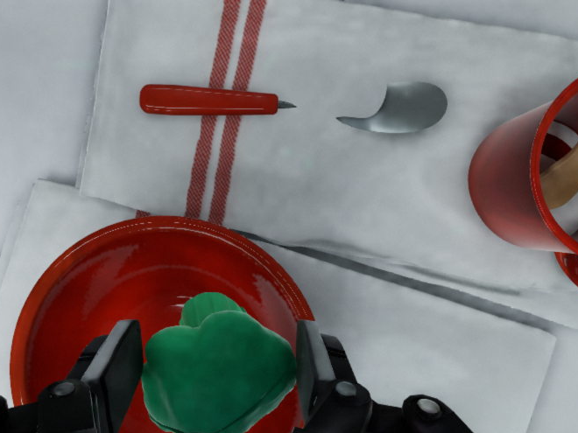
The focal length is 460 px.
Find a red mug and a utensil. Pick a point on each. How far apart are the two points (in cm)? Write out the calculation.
Red mug: at (509, 198), depth ≈ 23.1 cm
Utensil: at (220, 101), depth ≈ 27.3 cm
Gap across the image ≈ 16.0 cm
Depth gap = 27.3 - 23.1 = 4.2 cm
Distance = sqrt(gap across the image^2 + depth gap^2) = sqrt(16.0^2 + 4.2^2) = 16.5 cm
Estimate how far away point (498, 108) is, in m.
0.274
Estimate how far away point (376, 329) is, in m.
0.279
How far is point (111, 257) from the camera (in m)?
0.247
